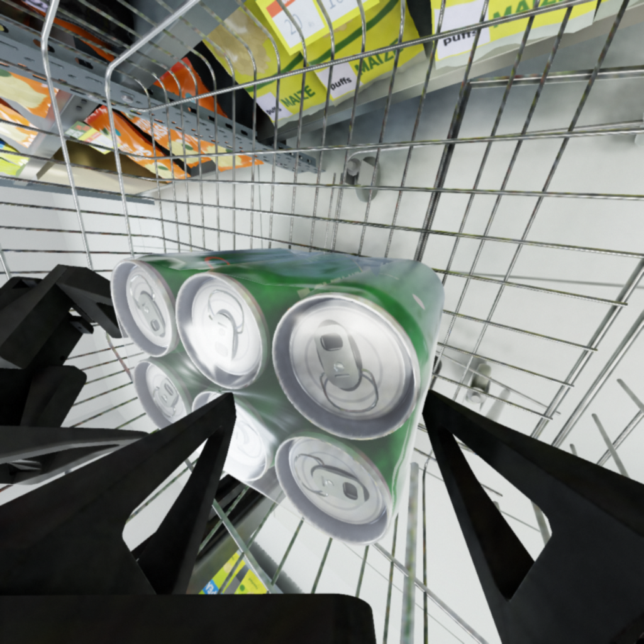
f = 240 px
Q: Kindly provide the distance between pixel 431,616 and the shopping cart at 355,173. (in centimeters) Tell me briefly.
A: My estimate is 149.5 centimetres.
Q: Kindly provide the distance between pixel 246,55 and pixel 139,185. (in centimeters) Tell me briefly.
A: My estimate is 101.1 centimetres.
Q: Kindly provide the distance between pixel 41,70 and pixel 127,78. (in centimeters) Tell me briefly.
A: My estimate is 11.1 centimetres.
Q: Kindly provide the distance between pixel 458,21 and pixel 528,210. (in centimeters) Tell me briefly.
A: My estimate is 35.5 centimetres.
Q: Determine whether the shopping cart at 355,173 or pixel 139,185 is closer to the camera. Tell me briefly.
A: The shopping cart at 355,173 is closer.
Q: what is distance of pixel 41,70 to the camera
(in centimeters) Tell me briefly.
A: It's about 33.2 centimetres away.
